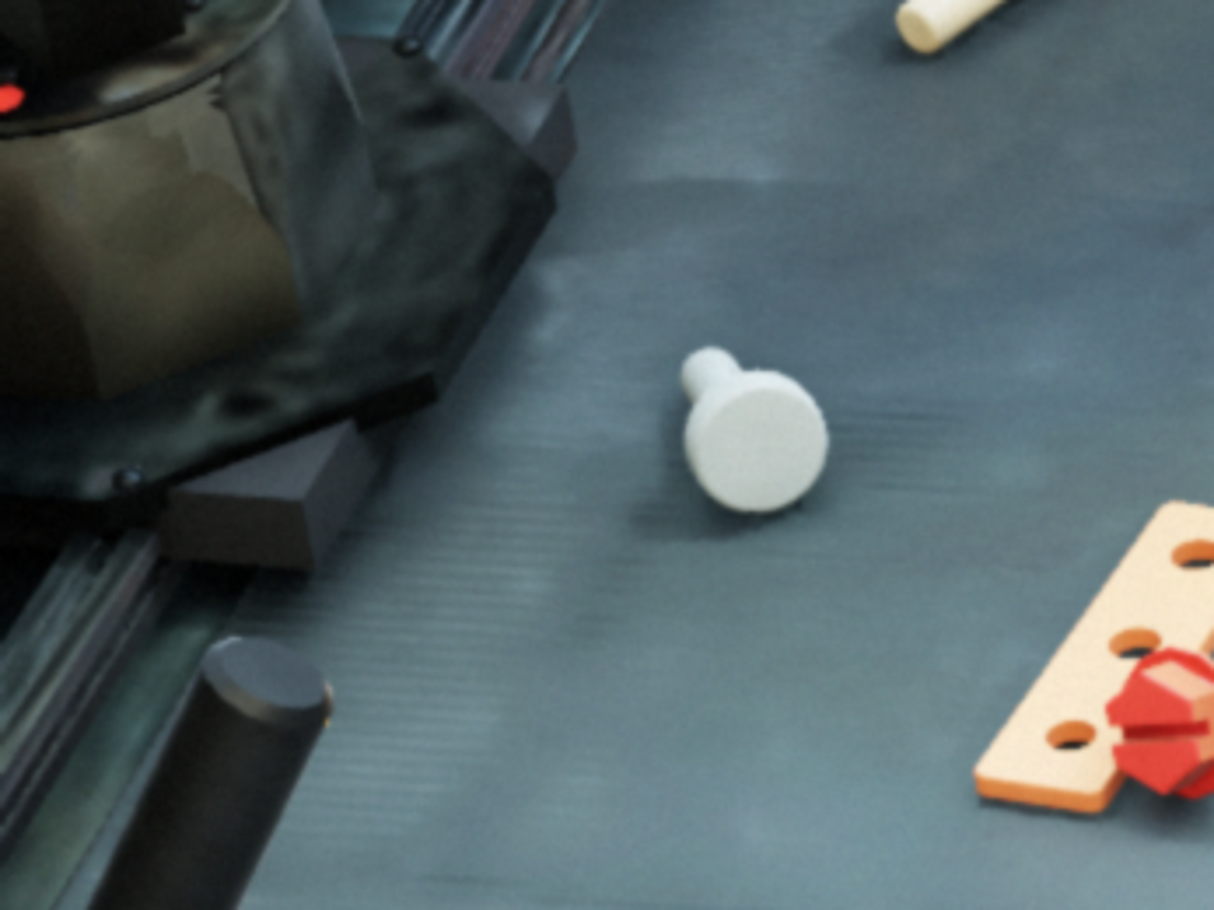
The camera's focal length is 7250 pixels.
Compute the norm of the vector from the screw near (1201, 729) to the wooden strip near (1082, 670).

6 centimetres

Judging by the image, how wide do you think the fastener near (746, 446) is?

3 centimetres

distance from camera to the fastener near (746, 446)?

168 centimetres

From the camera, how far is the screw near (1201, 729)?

157 centimetres

